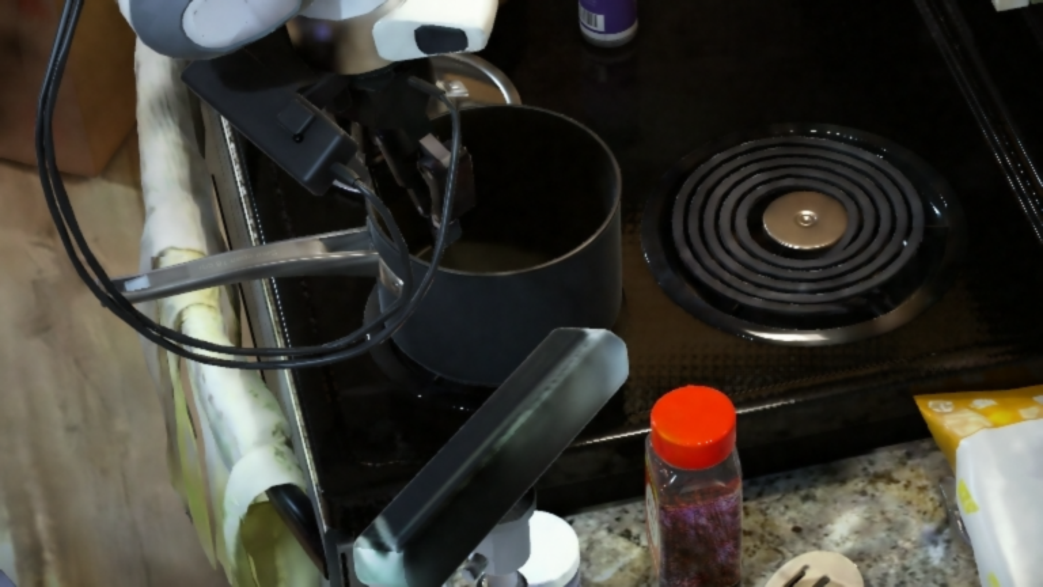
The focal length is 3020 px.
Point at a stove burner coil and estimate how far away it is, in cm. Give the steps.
Location: (792, 222)
Opposite edges: (672, 227), (924, 225)
Apparent span = sqrt((924 - 672)^2 + (227 - 225)^2) = 252 px
Real span: about 18.2 cm
Depth = focal length * real span / apparent span = 3020 * 18.2 / 252 = 218.1 cm
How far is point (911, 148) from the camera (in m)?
2.26
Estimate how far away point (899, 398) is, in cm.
208.5
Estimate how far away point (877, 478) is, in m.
2.10
